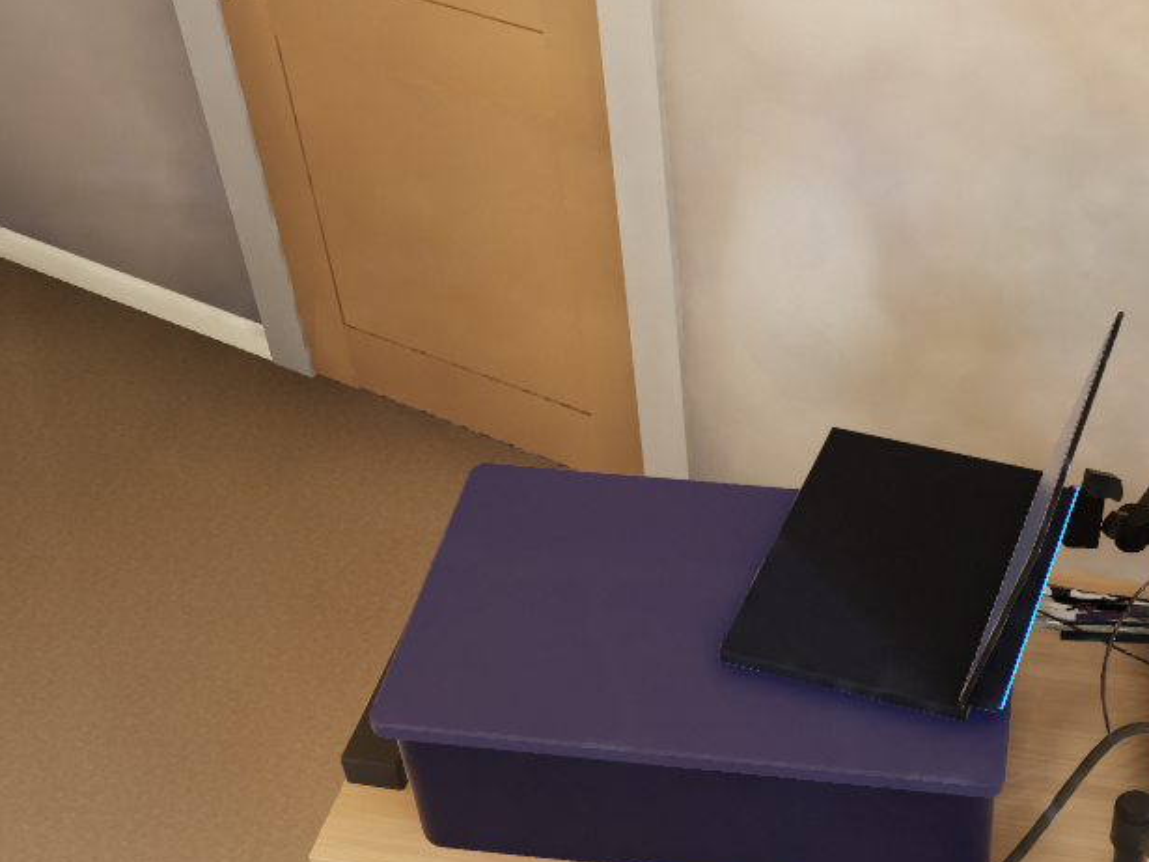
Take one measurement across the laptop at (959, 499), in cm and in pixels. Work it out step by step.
Physical size ≈ 29.7 cm
Endpoints: (820, 451), (1063, 535)
Size in the image = √((1063 − 820)² + (535 − 451)²) = 257 px
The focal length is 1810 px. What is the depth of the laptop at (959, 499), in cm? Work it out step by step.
Distance from the camera = focal length × physical size / size in the image = 1810 × 29.7 / 257 = 209.2 cm
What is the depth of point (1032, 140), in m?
2.616
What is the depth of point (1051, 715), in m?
2.092
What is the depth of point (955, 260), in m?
2.824
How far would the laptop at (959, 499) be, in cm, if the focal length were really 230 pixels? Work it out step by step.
Distance from the camera = focal length × physical size / size in the image = 230 × 29.7 / 257 = 26.6 cm
